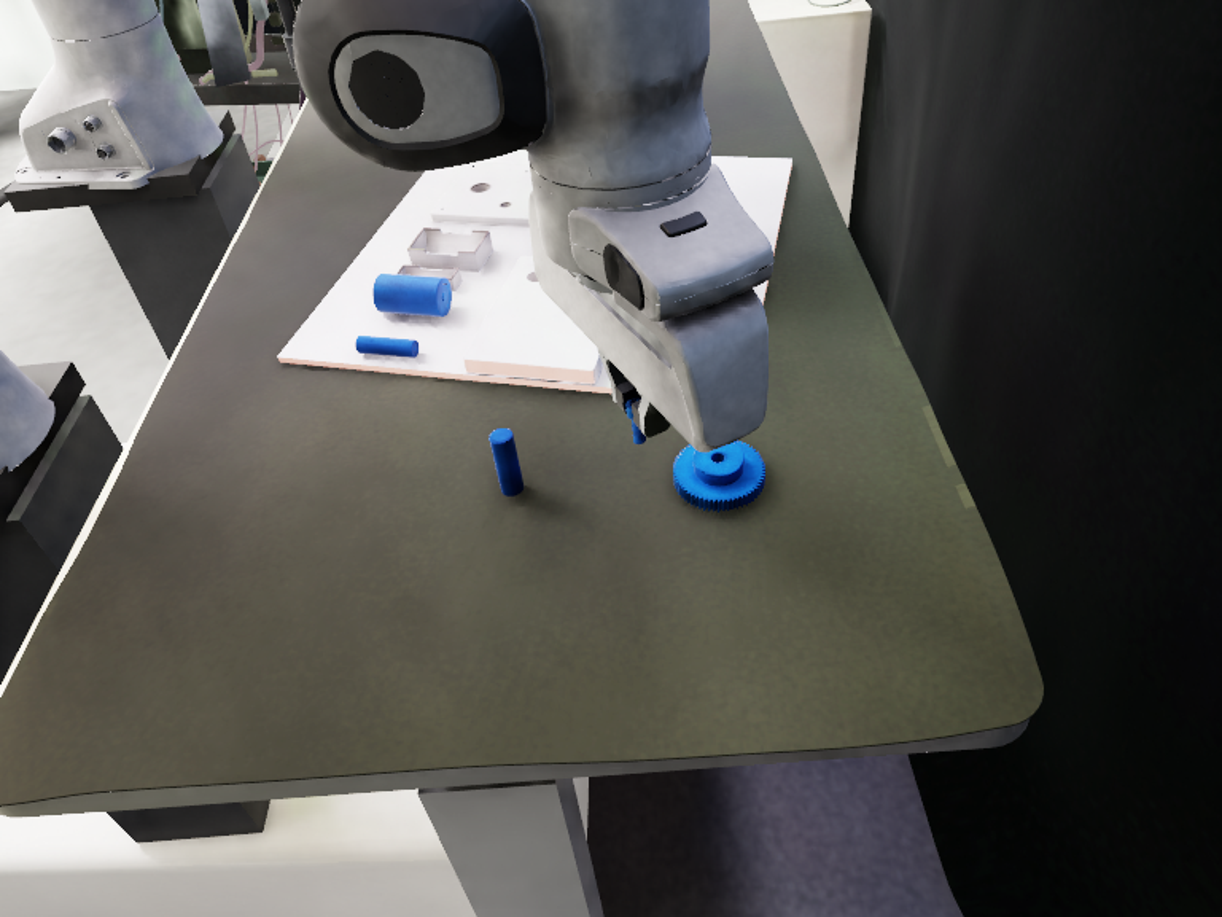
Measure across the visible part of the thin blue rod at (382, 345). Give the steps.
True size ≈ 5.2 cm
Edges: (355, 343), (418, 349)
Apparent size = sqrt((418 - 355)^2 + (349 - 343)^2) = 63 px
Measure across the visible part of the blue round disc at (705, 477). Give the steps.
True size ≈ 6.1 cm
Edges: (673, 480), (765, 474)
Apparent size = sqrt((765 - 673)^2 + (480 - 474)^2) = 92 px
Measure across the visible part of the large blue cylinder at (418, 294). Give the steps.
True size ≈ 6.5 cm
Edges: (372, 292), (451, 297)
Apparent size = sqrt((451 - 372)^2 + (297 - 292)^2) = 79 px
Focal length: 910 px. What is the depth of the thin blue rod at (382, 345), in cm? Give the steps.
Depth = focal length * true size / apparent size = 910 * 5.2 / 63 = 75.1 cm
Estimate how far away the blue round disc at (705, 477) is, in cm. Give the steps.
Depth = focal length * true size / apparent size = 910 * 6.1 / 92 = 60.3 cm
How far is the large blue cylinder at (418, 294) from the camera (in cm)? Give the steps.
Depth = focal length * true size / apparent size = 910 * 6.5 / 79 = 74.9 cm
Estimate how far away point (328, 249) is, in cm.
88.9
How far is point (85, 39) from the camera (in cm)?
91.4
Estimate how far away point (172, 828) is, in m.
0.982
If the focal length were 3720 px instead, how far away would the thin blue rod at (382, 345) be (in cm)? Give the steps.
Depth = focal length * true size / apparent size = 3720 * 5.2 / 63 = 307.0 cm
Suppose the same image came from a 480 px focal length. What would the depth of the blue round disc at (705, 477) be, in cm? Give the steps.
Depth = focal length * true size / apparent size = 480 * 6.1 / 92 = 31.8 cm
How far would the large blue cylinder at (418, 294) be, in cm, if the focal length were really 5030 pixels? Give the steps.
Depth = focal length * true size / apparent size = 5030 * 6.5 / 79 = 413.9 cm
